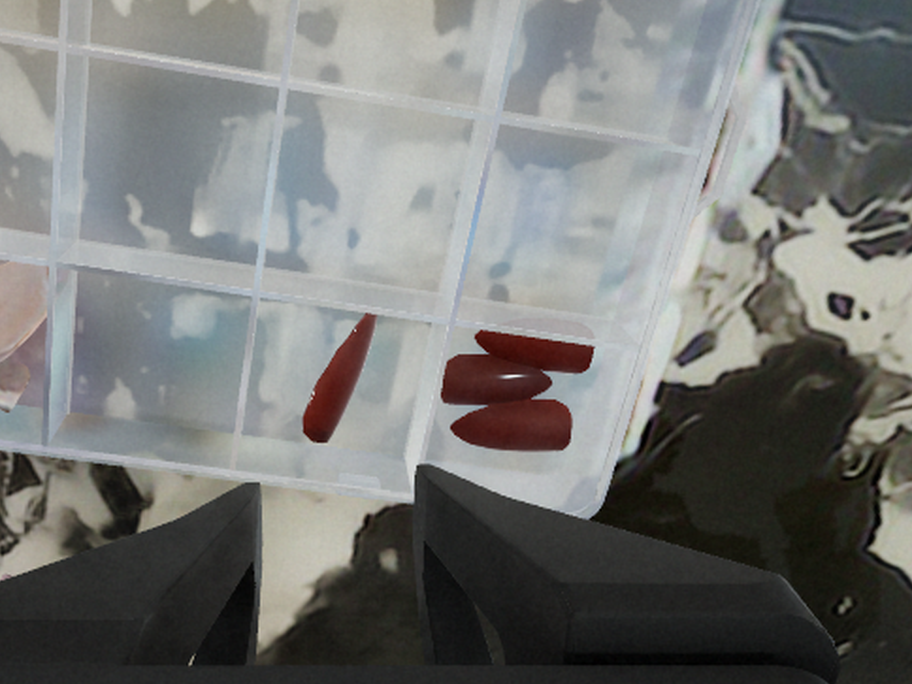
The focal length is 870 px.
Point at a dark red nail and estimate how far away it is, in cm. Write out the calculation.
Pixel: (488, 424)
Edge pixels: (450, 424), (572, 424)
Apparent size = 572 − 450 = 122 px
Real size ≈ 2.3 cm
Depth = focal length × real size / apparent size = 870 × 2.3 / 122 = 16.4 cm
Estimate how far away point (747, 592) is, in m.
0.06
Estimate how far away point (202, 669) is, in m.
0.06
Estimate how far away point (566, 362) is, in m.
0.16
